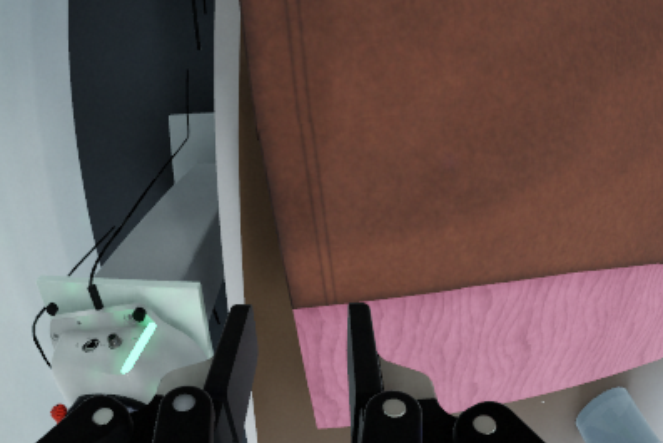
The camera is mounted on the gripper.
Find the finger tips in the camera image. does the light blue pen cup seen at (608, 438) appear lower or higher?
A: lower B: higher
A
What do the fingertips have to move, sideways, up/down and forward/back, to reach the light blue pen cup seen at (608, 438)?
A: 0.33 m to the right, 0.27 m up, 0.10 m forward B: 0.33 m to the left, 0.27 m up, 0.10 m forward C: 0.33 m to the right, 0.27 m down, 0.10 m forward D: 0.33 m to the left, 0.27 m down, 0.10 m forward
C
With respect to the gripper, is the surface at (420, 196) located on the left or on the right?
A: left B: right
B
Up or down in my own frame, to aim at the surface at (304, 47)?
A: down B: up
B
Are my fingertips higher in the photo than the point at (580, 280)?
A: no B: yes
A
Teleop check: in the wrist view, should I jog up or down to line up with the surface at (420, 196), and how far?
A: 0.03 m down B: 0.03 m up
B
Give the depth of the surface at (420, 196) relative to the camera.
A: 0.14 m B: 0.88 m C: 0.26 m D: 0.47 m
A
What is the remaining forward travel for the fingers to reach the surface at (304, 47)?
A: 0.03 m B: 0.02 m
A
